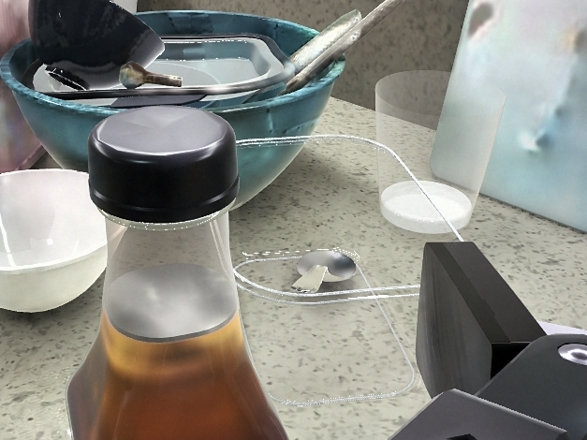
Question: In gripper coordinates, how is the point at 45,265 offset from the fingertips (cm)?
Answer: left 9.0, down 11.4, forward 29.0

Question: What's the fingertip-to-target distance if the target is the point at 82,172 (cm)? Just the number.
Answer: 42.6

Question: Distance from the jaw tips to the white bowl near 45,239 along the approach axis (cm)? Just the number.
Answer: 39.5

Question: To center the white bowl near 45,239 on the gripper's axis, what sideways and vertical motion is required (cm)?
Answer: left 11.3, down 13.6

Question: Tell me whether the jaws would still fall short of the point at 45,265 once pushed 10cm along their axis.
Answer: Yes

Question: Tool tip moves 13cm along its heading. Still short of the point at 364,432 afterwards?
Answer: Yes

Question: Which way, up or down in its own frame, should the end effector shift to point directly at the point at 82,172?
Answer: down

